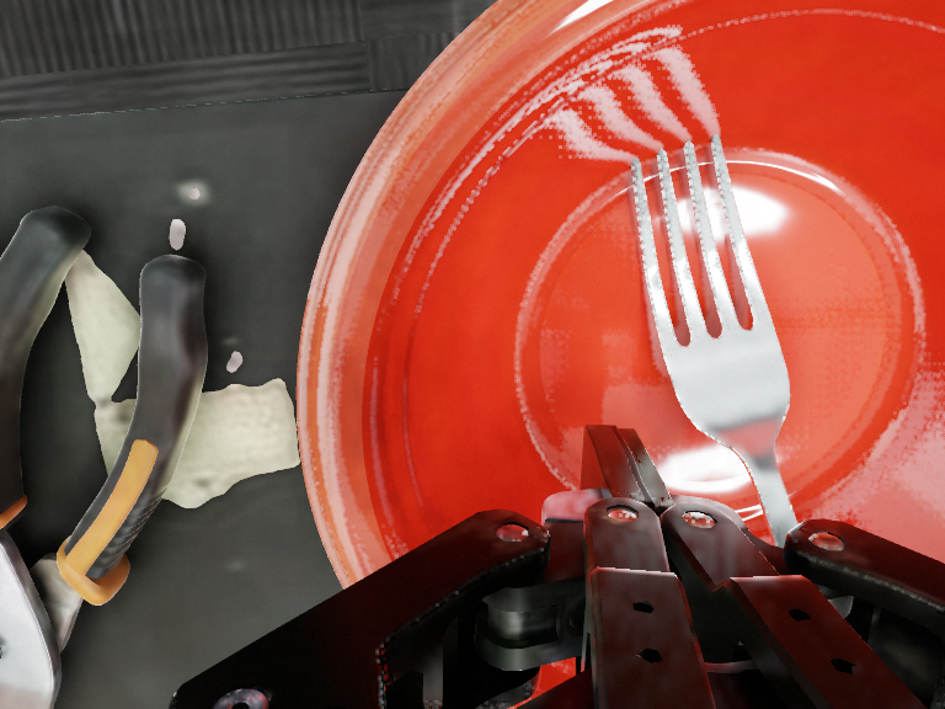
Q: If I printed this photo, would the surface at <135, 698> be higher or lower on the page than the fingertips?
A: lower
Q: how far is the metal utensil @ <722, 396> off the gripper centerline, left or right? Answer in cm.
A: 2.6 cm to the right
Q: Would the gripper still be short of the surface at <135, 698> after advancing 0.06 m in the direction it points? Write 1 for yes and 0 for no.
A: 0
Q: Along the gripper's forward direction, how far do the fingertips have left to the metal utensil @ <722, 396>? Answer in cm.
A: about 0.6 cm
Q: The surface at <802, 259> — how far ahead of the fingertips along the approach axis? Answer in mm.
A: about 20 mm
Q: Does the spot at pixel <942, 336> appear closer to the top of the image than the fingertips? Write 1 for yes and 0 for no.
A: 1
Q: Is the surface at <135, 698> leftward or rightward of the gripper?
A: left
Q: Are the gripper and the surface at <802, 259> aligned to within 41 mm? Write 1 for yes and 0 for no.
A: 0
